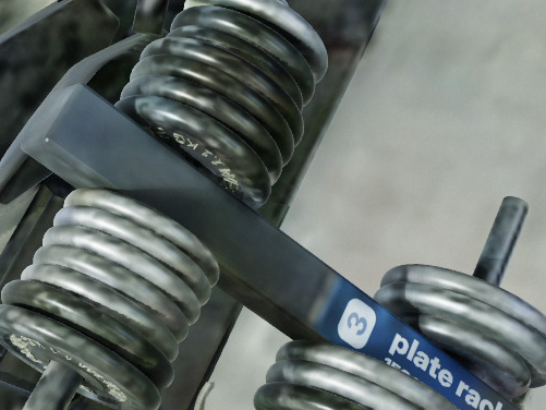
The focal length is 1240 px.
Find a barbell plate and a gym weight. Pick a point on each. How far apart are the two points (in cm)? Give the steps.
Barbell plate: at (75, 238), depth ~ 82.9 cm
Gym weight: at (125, 390), depth ~ 80.6 cm
Difference across the image ~ 10.3 cm
Depth difference = 82.9 - 80.6 = 2.3 cm
Distance = sqrt(difference across the image**2 + depth difference**2) = sqrt(10.3**2 + 2.3**2) = 10.6 cm
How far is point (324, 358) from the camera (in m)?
0.922
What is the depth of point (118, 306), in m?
0.805
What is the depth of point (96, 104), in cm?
85.5
